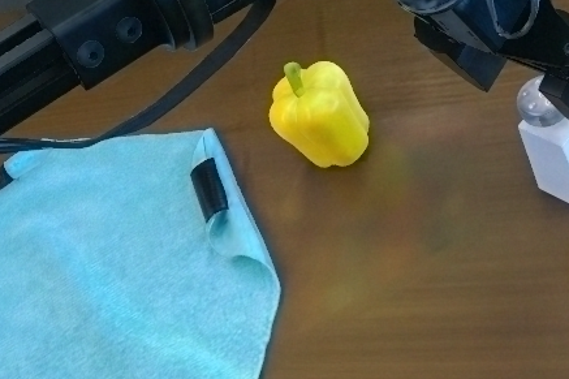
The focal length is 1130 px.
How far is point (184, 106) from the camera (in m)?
0.743
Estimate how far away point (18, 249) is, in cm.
73.4
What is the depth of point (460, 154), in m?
0.626
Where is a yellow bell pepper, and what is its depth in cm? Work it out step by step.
Location: (300, 102)
Edge pixels: (319, 62), (319, 165)
Apparent span = 165 - 62 = 103 px
Real span ≈ 6.1 cm
Distance from the camera = focal length * real span / apparent span = 1130 * 6.1 / 103 = 66.9 cm
